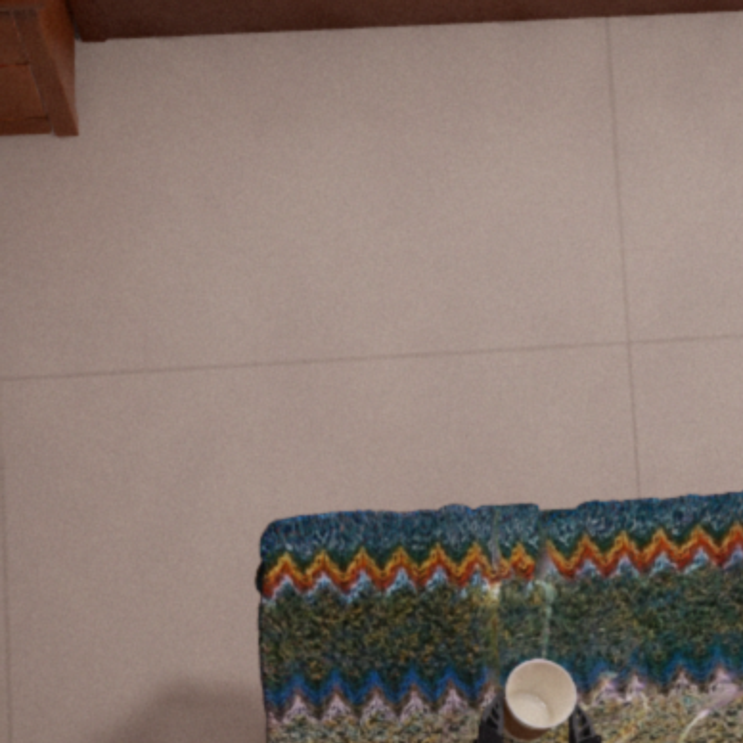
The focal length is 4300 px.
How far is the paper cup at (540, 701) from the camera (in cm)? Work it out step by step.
Actual span: about 8.2 cm
Edge pixels: (540, 658), (540, 737)
Span in the image = 737 - 658 = 79 px
Distance from the camera = focal length * actual span / span in the image = 4300 * 8.2 / 79 = 446.3 cm
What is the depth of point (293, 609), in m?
4.659
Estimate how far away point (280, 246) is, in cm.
549.5
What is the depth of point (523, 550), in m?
4.681
